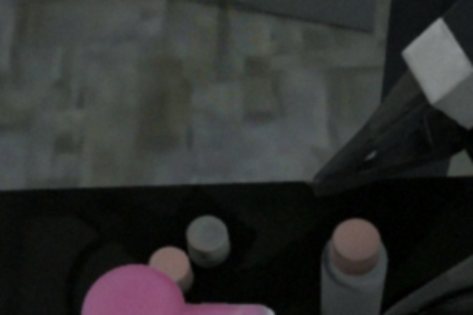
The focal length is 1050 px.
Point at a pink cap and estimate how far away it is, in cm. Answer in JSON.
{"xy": [349, 258], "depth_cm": 50.3}
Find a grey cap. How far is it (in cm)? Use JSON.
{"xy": [205, 243], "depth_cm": 59.2}
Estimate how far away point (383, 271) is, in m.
0.520
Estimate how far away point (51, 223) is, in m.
0.630
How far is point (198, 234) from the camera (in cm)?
59.5
